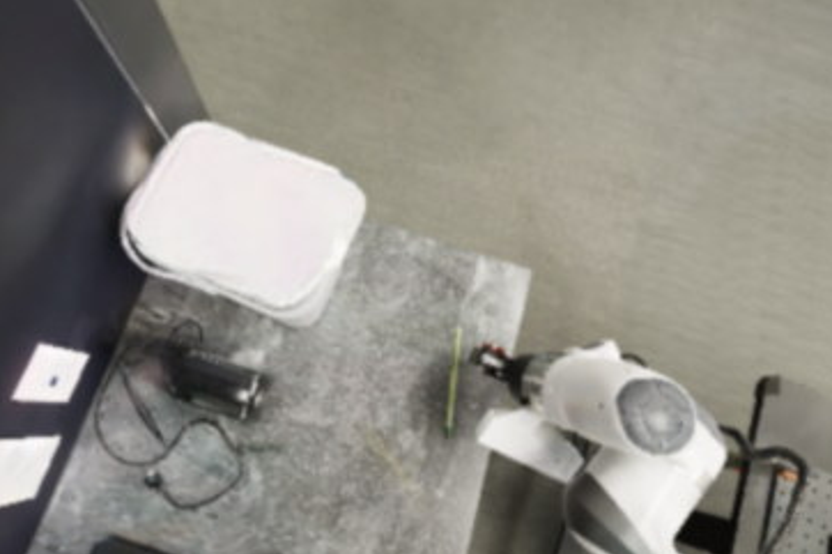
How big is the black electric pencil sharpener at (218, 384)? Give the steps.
Real size ≈ 12.8 cm
Edges: (179, 371), (266, 400)
Size in pixels = √((266 - 179)² + (400 - 371)²) = 92 px
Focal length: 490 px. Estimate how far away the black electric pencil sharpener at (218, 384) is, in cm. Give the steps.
Depth = focal length × real size / size in pixels = 490 × 12.8 / 92 = 68.2 cm
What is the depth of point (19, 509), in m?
0.664
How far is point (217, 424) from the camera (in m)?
0.757
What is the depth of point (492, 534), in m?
1.547
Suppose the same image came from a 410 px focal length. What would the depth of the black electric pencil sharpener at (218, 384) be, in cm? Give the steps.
Depth = focal length × real size / size in pixels = 410 × 12.8 / 92 = 57.0 cm
